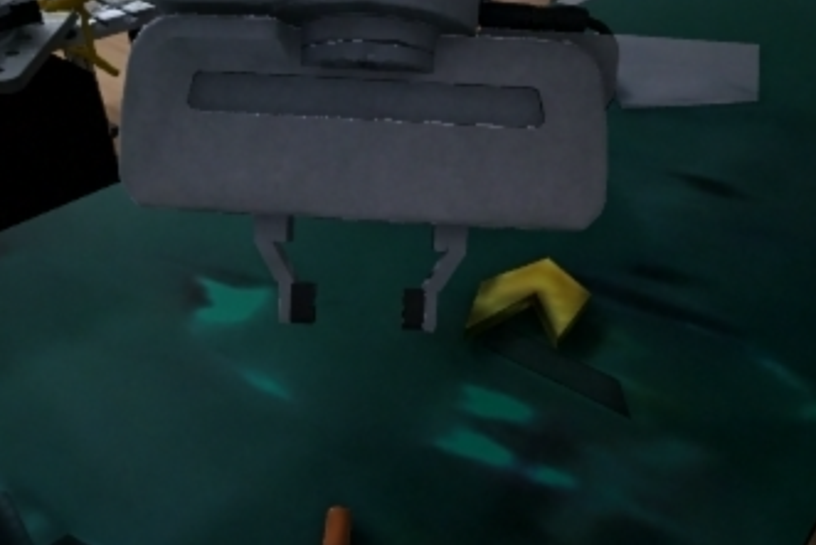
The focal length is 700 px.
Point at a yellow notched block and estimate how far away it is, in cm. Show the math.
Position in the image: (560, 297)
Edges: (475, 299), (589, 305)
Size in the image = √((589 - 475)² + (305 - 299)²) = 114 px
Physical size ≈ 7.4 cm
Distance = focal length · physical size / size in the image = 700 · 7.4 / 114 = 45.4 cm
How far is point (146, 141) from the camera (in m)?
0.282
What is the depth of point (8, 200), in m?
1.176
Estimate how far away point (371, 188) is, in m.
0.285
